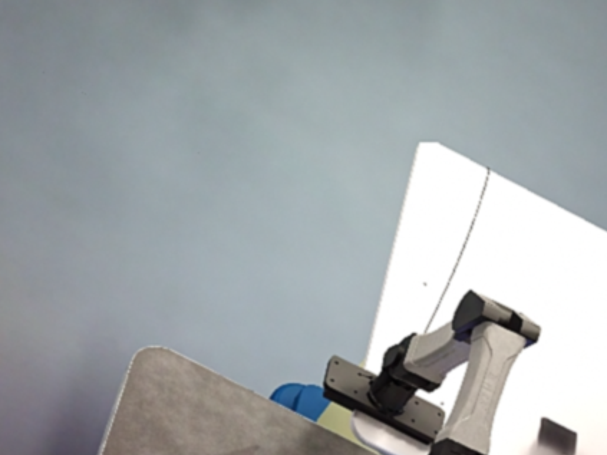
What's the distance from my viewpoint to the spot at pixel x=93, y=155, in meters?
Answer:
Approx. 5.55 m.
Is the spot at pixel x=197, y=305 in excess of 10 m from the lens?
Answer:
No.
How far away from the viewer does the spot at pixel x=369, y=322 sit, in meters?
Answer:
Approx. 5.61 m.
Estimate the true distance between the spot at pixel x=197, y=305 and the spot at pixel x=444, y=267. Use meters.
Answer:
Approx. 0.93 m.
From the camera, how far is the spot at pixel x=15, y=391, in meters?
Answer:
Approx. 5.04 m.
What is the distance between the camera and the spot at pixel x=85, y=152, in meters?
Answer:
Approx. 5.54 m.
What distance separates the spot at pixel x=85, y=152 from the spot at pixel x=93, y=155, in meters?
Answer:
Approx. 0.02 m.
